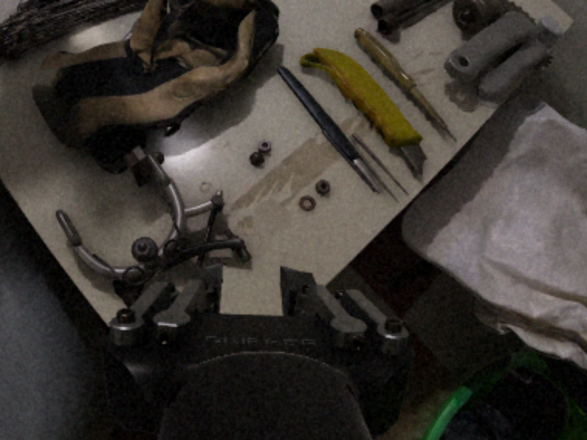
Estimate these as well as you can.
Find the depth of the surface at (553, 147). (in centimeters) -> Somewhere near 44.6 centimeters.
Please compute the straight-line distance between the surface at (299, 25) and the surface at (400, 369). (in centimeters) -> It's about 37.8 centimeters.
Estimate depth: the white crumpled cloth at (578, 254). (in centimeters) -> It's 42.9 centimeters away.
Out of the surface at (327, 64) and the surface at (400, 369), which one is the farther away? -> The surface at (327, 64).
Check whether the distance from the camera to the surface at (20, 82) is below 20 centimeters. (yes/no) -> No
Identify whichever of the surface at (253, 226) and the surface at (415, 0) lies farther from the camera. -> I'd go with the surface at (415, 0).
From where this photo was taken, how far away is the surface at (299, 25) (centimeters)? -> Depth: 40.5 centimeters.
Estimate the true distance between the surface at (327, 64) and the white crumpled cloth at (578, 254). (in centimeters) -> That's roughly 35.7 centimeters.
